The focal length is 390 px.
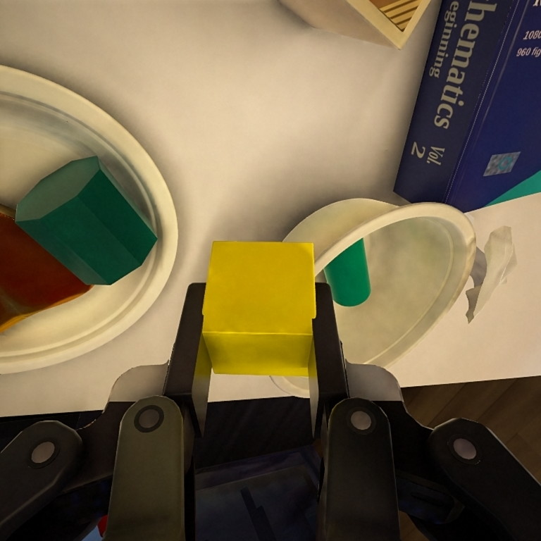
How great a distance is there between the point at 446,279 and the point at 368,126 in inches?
4.73

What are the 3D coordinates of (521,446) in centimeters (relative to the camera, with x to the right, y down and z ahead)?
(98.8, 69.1, 151.5)

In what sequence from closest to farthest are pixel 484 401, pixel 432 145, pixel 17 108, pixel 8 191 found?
1. pixel 17 108
2. pixel 8 191
3. pixel 432 145
4. pixel 484 401

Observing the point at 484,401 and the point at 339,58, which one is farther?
the point at 484,401

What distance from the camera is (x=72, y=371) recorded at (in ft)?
0.79

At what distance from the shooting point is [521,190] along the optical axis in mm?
261

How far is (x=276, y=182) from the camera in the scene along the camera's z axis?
22.4 centimetres

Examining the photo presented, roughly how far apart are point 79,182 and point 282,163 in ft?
0.36

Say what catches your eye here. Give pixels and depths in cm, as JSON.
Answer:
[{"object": "yellow block", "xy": [254, 278], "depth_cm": 10.7}, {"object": "dark green block", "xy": [106, 232], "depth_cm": 15.1}, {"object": "crumpled napkin", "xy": [503, 253], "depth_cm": 23.9}]

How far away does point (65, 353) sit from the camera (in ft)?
0.68

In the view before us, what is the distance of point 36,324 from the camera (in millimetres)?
203

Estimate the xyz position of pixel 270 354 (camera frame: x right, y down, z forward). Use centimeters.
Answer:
(0.0, 2.3, 10.7)

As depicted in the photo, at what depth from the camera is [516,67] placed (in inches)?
7.57

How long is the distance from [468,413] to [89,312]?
1.87m

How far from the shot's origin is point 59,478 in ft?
0.23

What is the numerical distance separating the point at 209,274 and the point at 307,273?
2.7cm

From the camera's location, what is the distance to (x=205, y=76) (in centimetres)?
17.3

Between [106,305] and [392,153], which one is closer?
[106,305]
